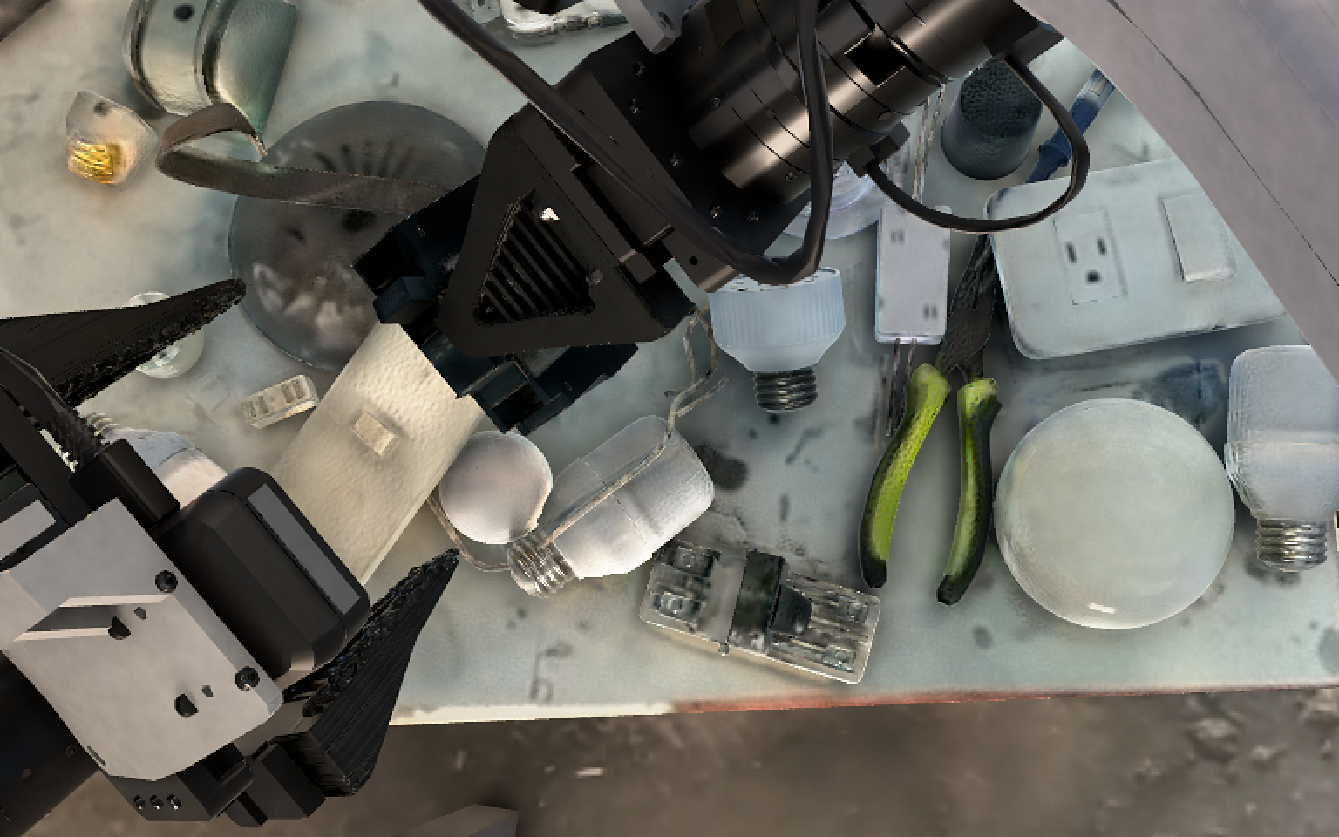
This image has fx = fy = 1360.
depth reading for the small cream terminal block = 584 millimeters.
direct distance the white bulb @ [586, 541]–the small white box @ [903, 244] = 185 millimeters.
